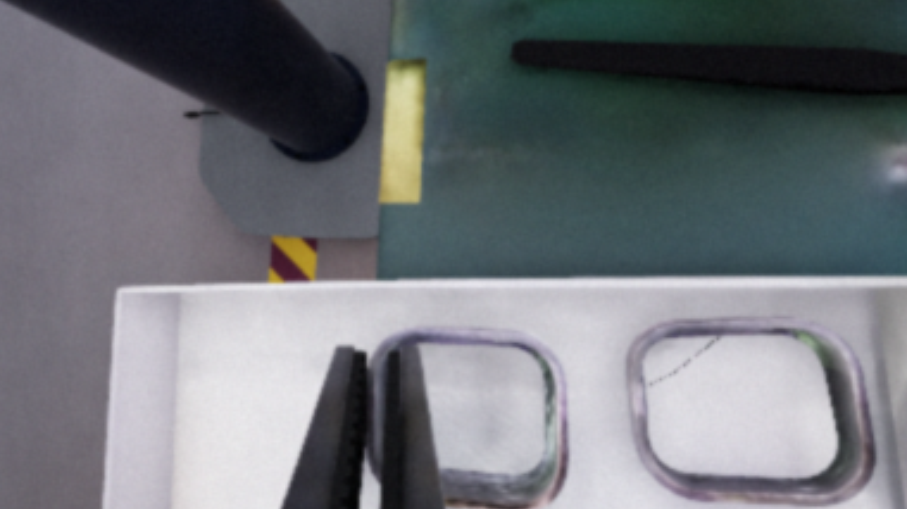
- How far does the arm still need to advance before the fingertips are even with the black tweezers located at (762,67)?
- 4 cm
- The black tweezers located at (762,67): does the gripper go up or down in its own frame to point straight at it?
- up
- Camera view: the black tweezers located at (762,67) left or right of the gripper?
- right
